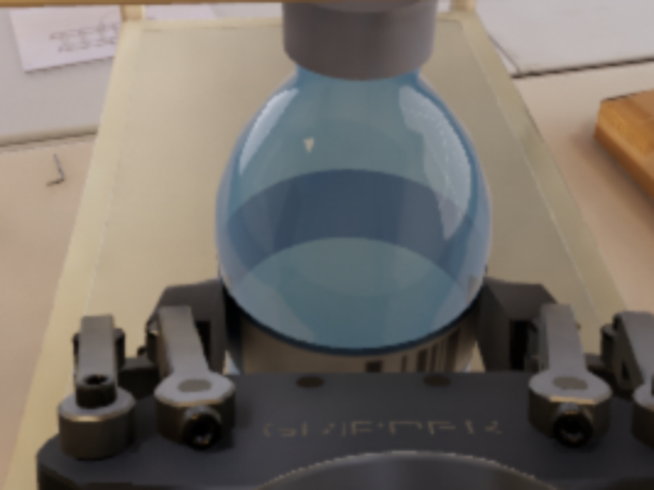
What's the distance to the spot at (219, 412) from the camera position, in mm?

Approx. 119 mm.

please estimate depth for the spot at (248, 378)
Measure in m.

Approx. 0.141 m.

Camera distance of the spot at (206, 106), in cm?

Approx. 51.9 cm.

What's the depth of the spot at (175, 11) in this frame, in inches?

Approx. 52.6 in.

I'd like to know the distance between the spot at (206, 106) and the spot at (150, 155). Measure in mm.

Approx. 58 mm.

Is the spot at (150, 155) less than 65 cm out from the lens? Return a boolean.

True

